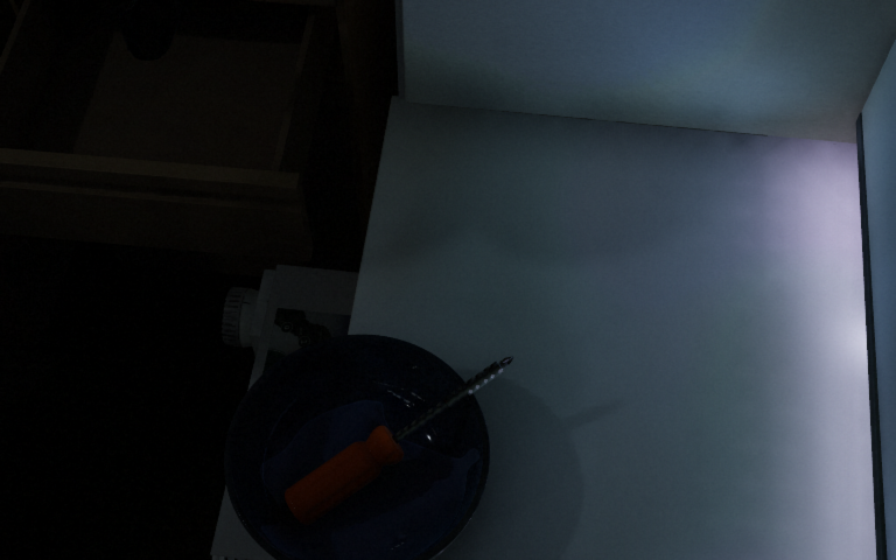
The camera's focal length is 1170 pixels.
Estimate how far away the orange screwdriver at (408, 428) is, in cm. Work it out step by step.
True span: about 19.0 cm
Opposite edges: (291, 511), (513, 356)
Apparent span = sqrt((513 - 291)^2 + (511 - 356)^2) = 271 px
Distance = focal length * true span / apparent span = 1170 * 19.0 / 271 = 82.0 cm
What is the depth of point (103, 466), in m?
1.693
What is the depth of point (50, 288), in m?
1.740
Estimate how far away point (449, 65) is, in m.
1.020
